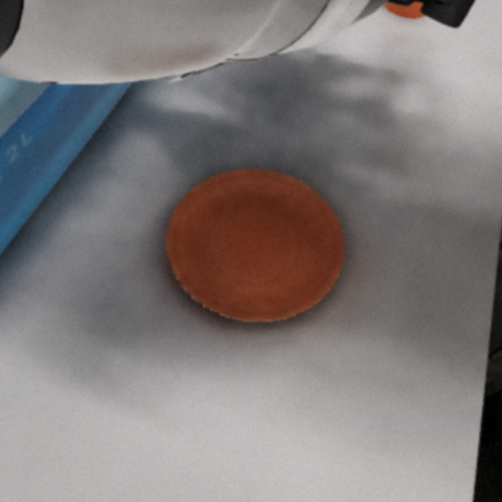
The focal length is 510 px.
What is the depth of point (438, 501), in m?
0.224
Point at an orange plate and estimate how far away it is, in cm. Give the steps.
Pixel: (253, 224)
Edges: (166, 245), (343, 245)
Apparent size = 343 − 166 = 177 px
True size ≈ 9.9 cm
Distance = focal length × true size / apparent size = 510 × 9.9 / 177 = 28.5 cm
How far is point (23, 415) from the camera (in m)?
0.241
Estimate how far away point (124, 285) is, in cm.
27.8
